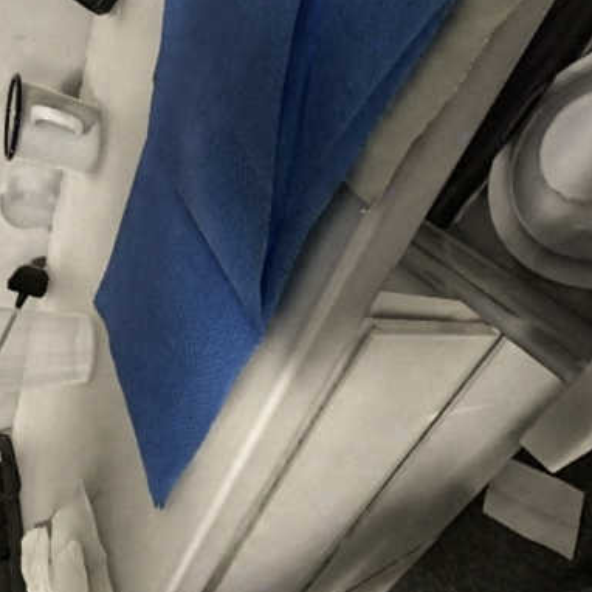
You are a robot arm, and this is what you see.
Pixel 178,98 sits 30cm from the camera.
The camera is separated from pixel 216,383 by 25cm.
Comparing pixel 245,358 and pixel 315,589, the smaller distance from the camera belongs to pixel 245,358.
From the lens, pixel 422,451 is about 45cm away.
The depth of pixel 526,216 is 29cm.
